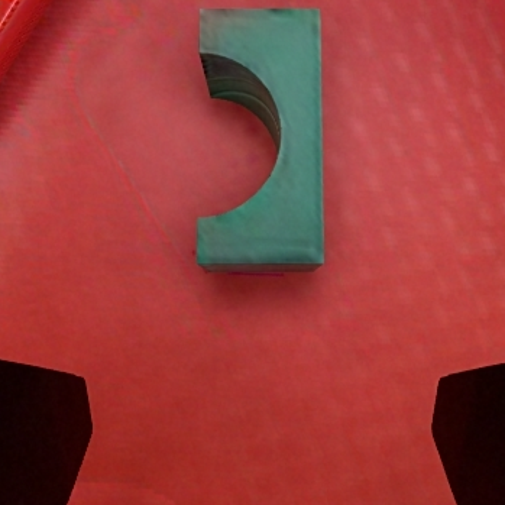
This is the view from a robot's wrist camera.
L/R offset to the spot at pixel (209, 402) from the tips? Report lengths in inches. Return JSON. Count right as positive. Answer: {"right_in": -0.5}
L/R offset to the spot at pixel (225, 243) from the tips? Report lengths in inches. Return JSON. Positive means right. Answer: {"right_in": -0.3}
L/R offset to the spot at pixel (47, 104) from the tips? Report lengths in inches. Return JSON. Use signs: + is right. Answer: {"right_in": -2.3}
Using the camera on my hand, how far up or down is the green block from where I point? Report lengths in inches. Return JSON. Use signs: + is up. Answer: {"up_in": 1.6}
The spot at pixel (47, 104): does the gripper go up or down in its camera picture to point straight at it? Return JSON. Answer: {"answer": "up"}
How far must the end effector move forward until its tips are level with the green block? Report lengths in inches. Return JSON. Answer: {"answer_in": 2.3}
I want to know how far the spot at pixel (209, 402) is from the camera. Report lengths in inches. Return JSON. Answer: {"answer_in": 6.2}
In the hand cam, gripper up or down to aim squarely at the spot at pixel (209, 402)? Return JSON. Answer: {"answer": "down"}
